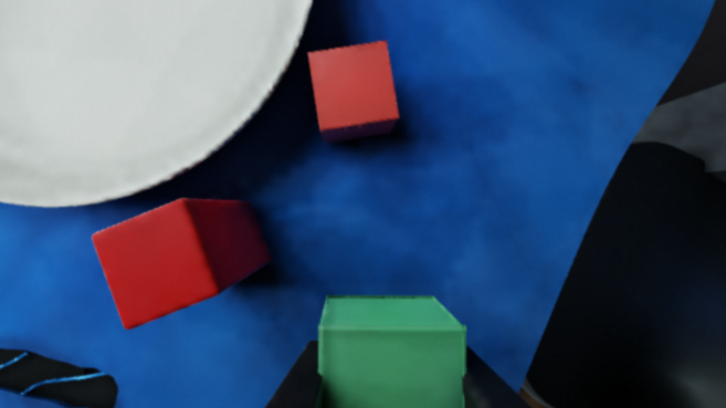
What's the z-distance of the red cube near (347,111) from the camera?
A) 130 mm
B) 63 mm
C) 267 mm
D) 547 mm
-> A
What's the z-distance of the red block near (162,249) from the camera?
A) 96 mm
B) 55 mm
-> A
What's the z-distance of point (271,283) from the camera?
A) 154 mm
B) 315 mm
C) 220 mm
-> A
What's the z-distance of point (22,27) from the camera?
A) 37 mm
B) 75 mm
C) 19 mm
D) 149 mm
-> D
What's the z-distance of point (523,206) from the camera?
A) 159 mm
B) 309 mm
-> A
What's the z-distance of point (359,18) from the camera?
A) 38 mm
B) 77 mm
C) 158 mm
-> C
